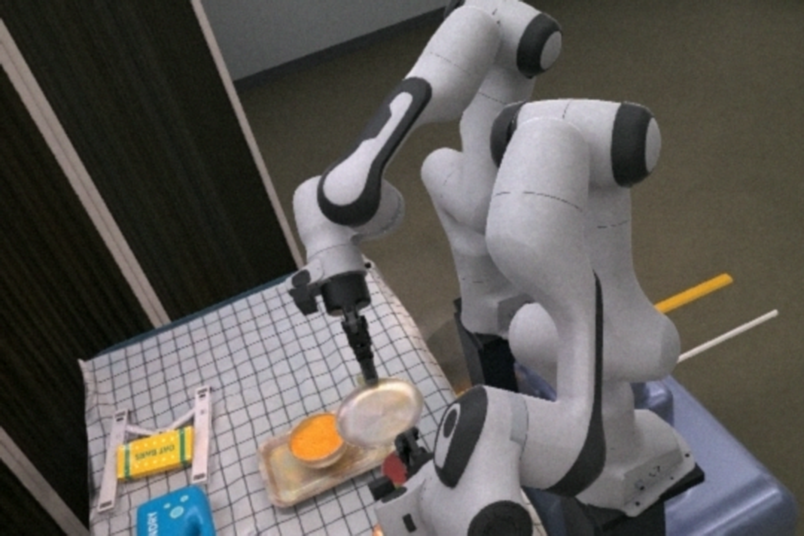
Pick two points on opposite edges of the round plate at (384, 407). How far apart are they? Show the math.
Actual span ≈ 13.8 cm
Edges: (342, 439), (415, 385)
Span in the image = √((415 - 342)² + (439 - 385)²) = 91 px
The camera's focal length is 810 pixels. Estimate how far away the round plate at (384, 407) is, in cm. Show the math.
Depth = focal length × actual span / span in the image = 810 × 13.8 / 91 = 122.8 cm
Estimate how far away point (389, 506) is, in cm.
90.7
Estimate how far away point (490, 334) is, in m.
1.74
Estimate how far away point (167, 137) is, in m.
2.15
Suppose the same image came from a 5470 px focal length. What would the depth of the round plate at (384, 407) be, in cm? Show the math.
Depth = focal length × actual span / span in the image = 5470 × 13.8 / 91 = 829.5 cm
